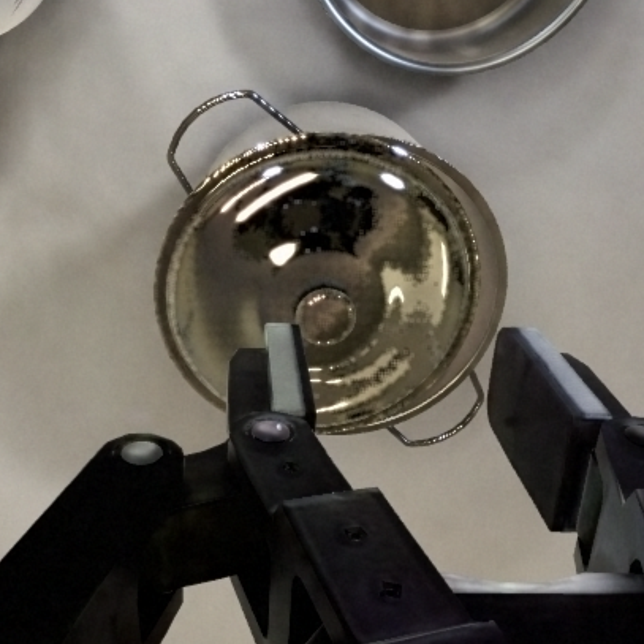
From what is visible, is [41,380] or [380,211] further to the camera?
[41,380]

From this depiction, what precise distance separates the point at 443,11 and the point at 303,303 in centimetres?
12.2

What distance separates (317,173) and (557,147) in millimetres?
124

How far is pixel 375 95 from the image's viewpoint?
0.974 ft

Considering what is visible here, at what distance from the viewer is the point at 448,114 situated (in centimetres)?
30.3

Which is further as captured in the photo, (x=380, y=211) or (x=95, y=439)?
(x=95, y=439)

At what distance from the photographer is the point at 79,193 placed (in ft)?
0.977

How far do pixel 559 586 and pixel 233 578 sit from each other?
48 mm

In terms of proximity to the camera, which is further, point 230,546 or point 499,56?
point 499,56

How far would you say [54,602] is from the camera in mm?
88

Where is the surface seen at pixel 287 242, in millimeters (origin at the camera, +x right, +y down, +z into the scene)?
(-9, -21, 231)

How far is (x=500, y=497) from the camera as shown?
14.83 inches

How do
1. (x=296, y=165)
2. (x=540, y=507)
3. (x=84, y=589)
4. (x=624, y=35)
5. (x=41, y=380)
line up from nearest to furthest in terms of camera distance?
(x=84, y=589) → (x=540, y=507) → (x=296, y=165) → (x=624, y=35) → (x=41, y=380)

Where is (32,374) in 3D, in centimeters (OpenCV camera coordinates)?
(-11.2, 2.0, 32.5)

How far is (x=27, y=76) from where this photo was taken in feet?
0.914

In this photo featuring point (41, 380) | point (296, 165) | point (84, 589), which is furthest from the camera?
point (41, 380)

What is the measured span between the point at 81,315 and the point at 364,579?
0.250 meters

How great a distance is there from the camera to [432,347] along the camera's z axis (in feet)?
0.830

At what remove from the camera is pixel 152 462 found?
113 mm

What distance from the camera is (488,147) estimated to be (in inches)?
12.21

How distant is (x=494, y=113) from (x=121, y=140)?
132 mm

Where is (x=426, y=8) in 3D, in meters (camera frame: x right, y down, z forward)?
(0.035, -0.105, 0.286)
